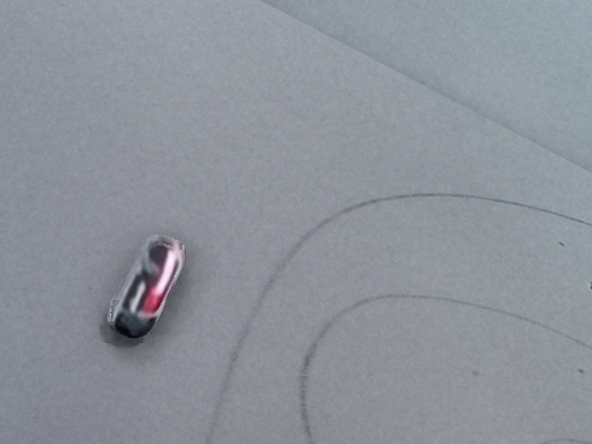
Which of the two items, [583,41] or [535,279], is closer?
[535,279]

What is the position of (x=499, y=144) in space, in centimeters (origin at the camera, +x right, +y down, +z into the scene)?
(15.1, -5.7, 62.1)

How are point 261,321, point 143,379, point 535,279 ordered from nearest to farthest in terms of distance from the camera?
point 143,379
point 261,321
point 535,279

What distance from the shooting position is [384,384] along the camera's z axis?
0.46 metres

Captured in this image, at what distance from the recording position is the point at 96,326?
44.6cm

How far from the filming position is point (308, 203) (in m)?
0.54

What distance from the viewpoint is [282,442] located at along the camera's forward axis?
42.3 cm

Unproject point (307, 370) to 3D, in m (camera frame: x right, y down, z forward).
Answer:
(0.006, 0.080, 0.454)

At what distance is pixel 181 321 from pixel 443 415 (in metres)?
0.15

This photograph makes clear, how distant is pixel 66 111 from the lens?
55.0 centimetres

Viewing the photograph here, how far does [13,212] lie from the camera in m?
0.48

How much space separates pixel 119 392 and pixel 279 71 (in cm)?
29.4

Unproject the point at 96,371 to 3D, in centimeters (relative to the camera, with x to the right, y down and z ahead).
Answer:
(-10.2, 7.6, 42.8)

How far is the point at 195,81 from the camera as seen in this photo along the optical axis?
59.7cm

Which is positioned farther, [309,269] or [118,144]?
[118,144]

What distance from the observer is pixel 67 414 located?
409 millimetres

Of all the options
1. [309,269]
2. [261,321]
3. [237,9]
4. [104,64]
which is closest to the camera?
[261,321]

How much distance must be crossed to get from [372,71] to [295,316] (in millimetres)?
250

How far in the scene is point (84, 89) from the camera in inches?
22.35

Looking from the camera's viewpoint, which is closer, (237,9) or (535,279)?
(535,279)

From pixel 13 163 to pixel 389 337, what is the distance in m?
0.25

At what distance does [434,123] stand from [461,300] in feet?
0.54

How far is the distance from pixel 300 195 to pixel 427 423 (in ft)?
0.56
